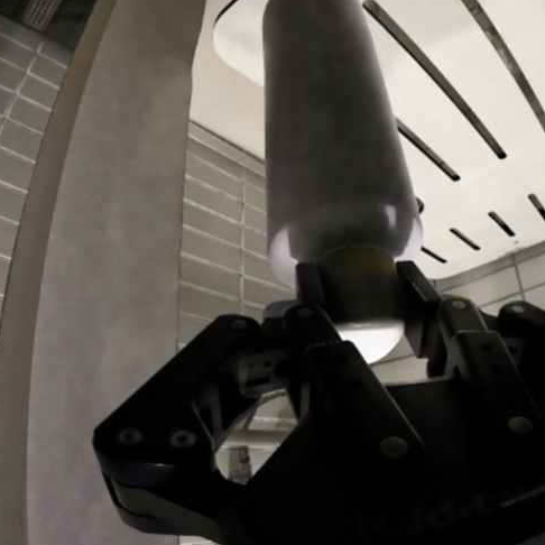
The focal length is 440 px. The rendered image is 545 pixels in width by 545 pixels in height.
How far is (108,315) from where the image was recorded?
33.0 centimetres

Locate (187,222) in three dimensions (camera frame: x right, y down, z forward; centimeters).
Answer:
(-21.2, -12.3, 108.5)

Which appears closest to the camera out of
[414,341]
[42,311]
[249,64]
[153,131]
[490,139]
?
[414,341]

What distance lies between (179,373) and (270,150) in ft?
0.397

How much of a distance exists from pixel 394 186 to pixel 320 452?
108mm

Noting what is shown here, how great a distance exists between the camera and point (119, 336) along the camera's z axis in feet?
1.069

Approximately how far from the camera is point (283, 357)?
0.120 m

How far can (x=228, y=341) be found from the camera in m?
0.111

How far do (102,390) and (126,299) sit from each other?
7.5cm

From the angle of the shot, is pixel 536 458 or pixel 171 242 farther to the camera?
pixel 171 242

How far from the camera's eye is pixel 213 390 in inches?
3.99

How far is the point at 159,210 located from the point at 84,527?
267mm

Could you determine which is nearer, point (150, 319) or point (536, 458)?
point (536, 458)

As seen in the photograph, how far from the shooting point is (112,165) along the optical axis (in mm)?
382

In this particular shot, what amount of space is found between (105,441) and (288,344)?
2.26 inches

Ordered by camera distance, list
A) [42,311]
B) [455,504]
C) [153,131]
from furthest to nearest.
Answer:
1. [153,131]
2. [42,311]
3. [455,504]

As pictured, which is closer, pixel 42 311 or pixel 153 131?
pixel 42 311

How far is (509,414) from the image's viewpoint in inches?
2.90

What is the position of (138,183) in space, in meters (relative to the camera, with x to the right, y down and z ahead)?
(-0.121, -0.078, 0.380)

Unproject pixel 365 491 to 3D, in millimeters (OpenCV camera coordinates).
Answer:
(15, 38, 68)

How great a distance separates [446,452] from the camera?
75mm

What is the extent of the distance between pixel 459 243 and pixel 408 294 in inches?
32.96

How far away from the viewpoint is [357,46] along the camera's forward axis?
7.54 inches
